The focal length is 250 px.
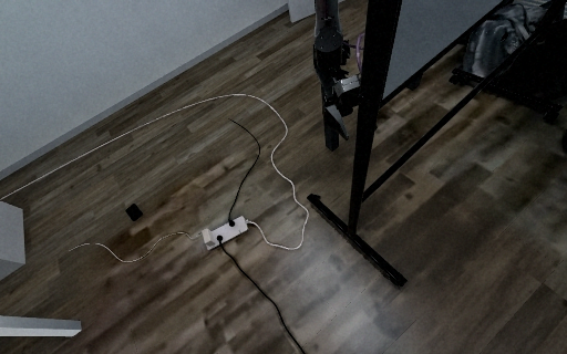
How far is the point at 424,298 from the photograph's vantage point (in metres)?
1.014

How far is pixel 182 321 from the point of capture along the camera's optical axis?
1.148m

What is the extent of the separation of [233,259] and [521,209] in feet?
4.474

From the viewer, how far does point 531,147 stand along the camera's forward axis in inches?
49.52

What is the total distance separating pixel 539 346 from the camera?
34.40 inches

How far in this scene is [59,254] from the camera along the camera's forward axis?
1.475m

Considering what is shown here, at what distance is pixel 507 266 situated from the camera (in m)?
1.016

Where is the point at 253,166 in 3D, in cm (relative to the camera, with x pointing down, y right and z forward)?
(-6.6, -19.0, 153.4)

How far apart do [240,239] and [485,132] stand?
1.456 metres

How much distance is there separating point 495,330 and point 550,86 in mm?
1270

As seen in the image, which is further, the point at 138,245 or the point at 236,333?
the point at 138,245

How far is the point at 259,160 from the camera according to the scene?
5.093 feet

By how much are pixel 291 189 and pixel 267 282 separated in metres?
0.504

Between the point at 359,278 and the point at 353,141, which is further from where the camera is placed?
the point at 353,141

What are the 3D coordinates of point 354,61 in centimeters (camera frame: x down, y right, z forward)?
(-88.1, 54.4, 187.5)

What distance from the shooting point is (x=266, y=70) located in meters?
2.033

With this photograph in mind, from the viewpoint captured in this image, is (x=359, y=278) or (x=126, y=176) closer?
(x=359, y=278)
